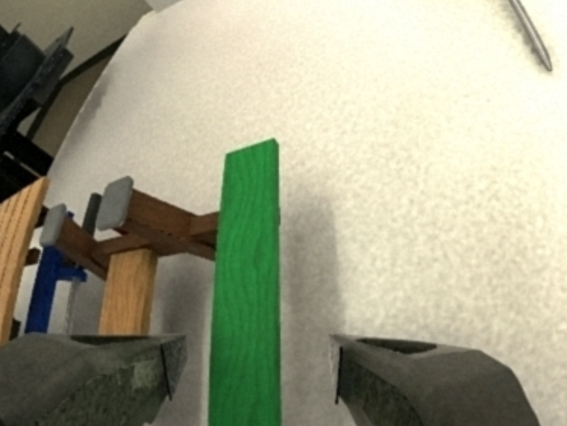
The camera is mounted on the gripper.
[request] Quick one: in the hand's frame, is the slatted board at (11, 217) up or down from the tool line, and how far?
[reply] Up: 1.7 inches.
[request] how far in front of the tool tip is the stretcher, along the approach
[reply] 2.2 inches.
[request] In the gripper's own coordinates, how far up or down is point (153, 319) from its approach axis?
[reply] Down: 1.0 inches.
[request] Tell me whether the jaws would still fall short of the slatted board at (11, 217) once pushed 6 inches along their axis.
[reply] Nope.
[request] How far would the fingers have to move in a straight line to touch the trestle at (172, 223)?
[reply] 3.0 inches.
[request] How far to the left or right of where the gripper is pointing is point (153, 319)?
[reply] Left: 3.1 inches.
